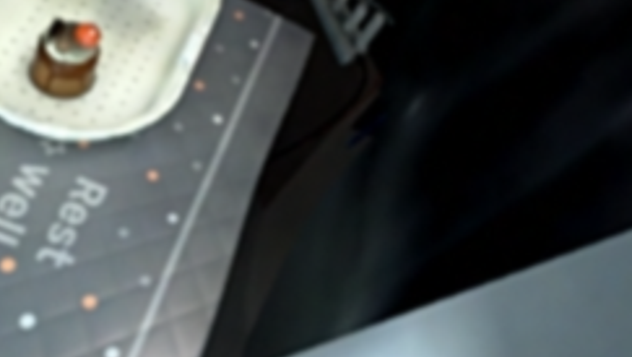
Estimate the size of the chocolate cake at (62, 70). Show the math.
Real size ≈ 7.5 cm
Edges: (58, 98), (71, 21)
Apparent size = √((71 - 58)² + (98 - 21)²) = 78 px
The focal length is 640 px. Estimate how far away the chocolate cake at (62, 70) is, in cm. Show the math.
Depth = focal length · real size / apparent size = 640 · 7.5 / 78 = 61.5 cm
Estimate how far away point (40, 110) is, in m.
0.585
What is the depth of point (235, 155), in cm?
65.7
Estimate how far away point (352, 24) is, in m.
1.277
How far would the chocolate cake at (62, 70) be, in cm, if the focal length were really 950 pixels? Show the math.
Depth = focal length · real size / apparent size = 950 · 7.5 / 78 = 91.3 cm
